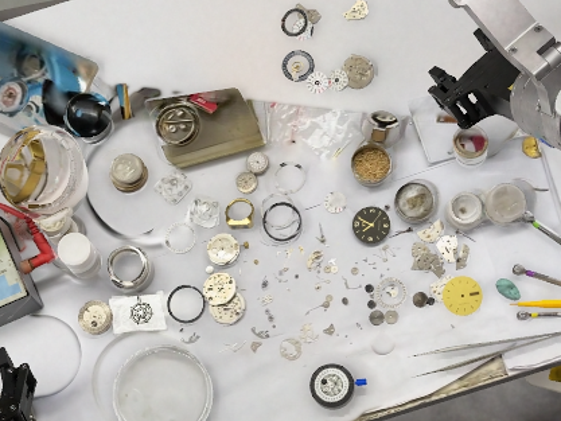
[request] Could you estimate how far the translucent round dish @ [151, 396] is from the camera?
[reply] That's 1.74 m.
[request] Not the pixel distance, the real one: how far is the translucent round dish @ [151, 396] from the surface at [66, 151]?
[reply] About 0.20 m, straight-line.
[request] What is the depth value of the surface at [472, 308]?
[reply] Approximately 1.73 m.
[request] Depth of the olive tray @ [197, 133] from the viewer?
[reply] About 1.78 m.
